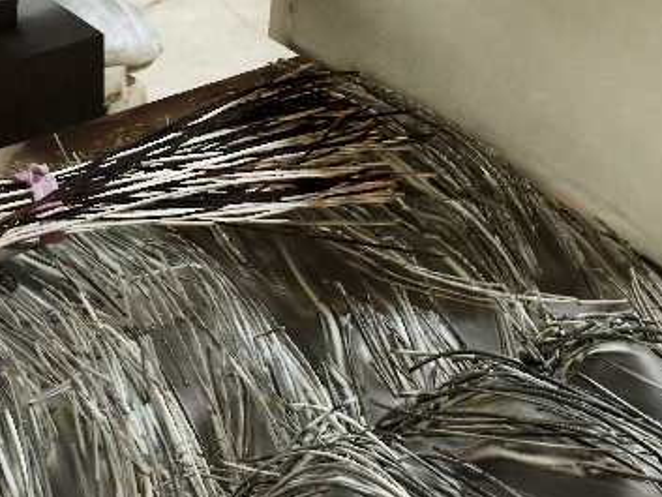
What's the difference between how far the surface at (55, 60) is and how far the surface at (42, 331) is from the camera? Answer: 0.253 m behind.
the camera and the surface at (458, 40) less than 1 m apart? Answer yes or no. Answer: yes
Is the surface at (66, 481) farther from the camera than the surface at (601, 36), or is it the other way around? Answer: Probably the surface at (601, 36).
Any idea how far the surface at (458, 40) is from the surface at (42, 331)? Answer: My estimate is 0.274 m.
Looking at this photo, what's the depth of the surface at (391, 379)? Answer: It's roughly 0.505 m from the lens.
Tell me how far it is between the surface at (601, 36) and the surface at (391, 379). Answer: About 0.194 m.
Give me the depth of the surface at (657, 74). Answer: About 0.563 m from the camera.
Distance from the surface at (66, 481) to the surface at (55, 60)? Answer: Straight line: 0.386 m.
